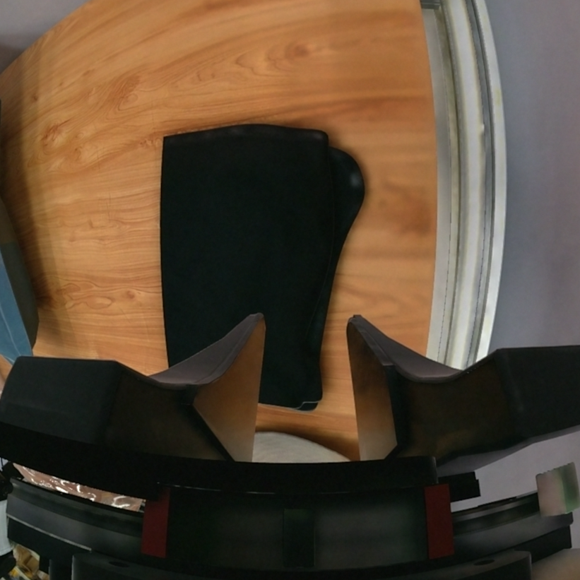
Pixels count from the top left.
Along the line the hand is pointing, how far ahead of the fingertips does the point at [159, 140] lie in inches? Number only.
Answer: 6.2
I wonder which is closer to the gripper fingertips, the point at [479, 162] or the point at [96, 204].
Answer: point at [479, 162]
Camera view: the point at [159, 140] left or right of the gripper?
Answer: left
